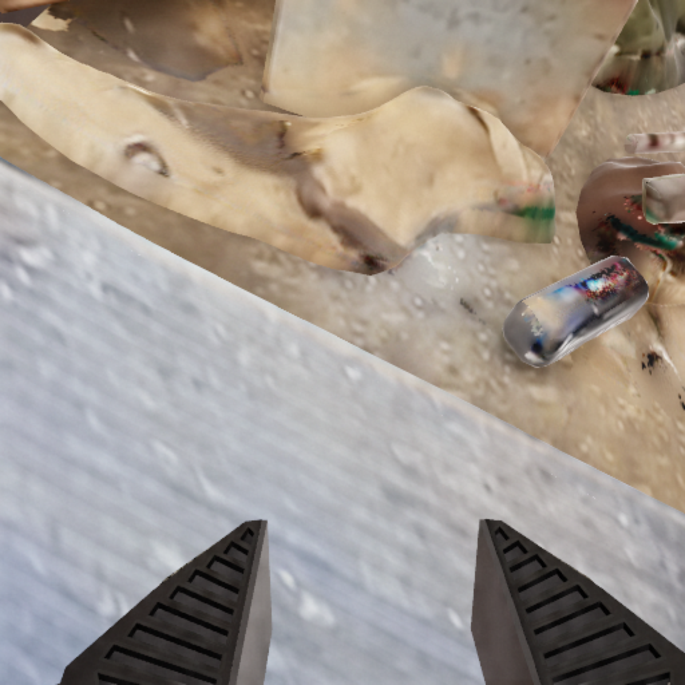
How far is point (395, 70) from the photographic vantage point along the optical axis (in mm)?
458

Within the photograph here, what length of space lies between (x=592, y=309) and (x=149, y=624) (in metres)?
0.340

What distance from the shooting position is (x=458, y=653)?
25.4cm

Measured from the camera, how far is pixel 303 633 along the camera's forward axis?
24.5 cm

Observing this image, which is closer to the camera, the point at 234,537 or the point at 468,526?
the point at 234,537

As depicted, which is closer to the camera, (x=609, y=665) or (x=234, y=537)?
(x=609, y=665)

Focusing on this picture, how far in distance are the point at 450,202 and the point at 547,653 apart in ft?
1.240

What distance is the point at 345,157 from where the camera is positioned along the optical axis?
427 mm

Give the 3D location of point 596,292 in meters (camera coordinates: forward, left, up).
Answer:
(0.405, -0.148, 0.029)

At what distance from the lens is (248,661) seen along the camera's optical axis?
11.2 cm

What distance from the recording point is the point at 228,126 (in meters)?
0.434

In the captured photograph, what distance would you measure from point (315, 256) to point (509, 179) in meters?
0.145

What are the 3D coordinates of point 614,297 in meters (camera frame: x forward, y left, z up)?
(0.407, -0.160, 0.026)

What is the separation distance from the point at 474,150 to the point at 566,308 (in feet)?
0.417

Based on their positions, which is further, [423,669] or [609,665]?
[423,669]

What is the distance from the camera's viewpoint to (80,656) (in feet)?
0.342

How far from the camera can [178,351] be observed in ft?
0.957
